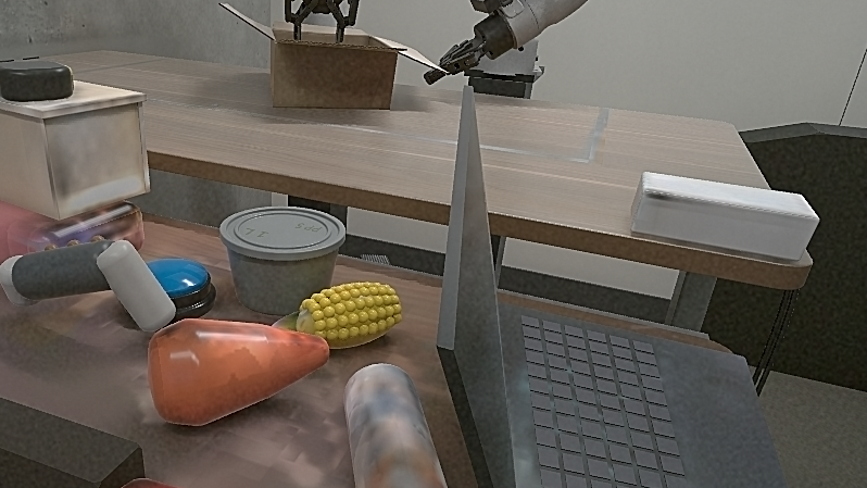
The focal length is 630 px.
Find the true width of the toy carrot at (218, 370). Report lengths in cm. Close to 6.1 cm.
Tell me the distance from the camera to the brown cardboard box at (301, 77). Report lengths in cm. It's 106.9 cm away.
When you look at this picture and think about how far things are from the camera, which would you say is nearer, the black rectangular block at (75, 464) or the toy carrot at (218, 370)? The black rectangular block.
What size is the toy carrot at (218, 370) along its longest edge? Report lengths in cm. About 11.5 cm.
